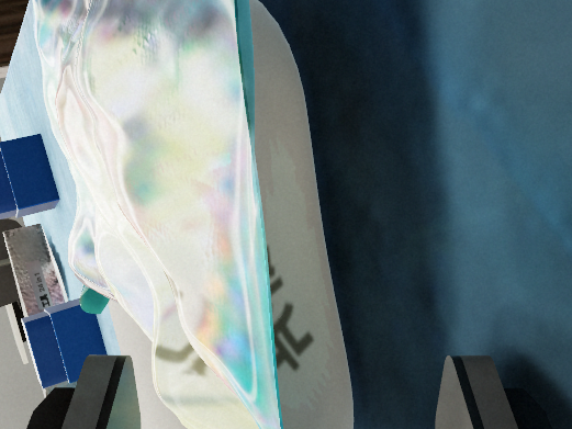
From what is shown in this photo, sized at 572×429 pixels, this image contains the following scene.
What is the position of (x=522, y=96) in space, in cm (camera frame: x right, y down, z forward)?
(3.5, -1.8, 10.7)

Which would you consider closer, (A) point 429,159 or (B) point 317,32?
(A) point 429,159

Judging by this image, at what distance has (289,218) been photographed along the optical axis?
0.531 feet

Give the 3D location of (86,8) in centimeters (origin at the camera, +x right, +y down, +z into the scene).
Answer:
(-5.9, -6.1, 21.1)

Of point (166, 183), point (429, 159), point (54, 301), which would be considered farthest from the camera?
point (54, 301)

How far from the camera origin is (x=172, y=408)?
0.175m

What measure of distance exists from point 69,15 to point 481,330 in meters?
0.161

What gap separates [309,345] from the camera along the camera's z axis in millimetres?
168

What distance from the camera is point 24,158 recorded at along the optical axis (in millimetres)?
632

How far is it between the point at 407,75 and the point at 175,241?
0.060m

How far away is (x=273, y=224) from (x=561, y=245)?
6.6 centimetres

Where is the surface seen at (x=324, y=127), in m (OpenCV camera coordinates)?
(0.009, -0.020, 0.164)

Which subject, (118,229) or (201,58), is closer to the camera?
(201,58)

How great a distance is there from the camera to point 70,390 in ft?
0.386

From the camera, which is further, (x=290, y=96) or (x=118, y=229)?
(x=118, y=229)

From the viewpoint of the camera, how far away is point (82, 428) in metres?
0.106

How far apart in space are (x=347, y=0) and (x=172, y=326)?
8.7 cm

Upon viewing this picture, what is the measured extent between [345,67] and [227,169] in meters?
0.034

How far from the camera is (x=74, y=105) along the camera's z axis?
200 millimetres

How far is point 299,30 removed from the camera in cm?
16.3

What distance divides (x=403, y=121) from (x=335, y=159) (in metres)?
0.030

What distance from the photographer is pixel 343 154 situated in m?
0.160

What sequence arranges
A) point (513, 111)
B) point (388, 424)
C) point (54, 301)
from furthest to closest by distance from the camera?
point (54, 301) > point (388, 424) > point (513, 111)
